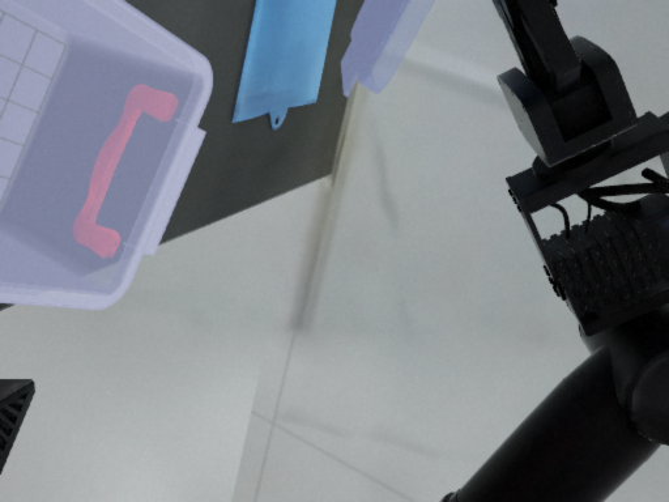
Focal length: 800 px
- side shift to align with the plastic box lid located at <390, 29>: Right 9cm
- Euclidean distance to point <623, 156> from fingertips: 38cm
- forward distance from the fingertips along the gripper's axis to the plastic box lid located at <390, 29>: 14cm
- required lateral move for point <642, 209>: Right
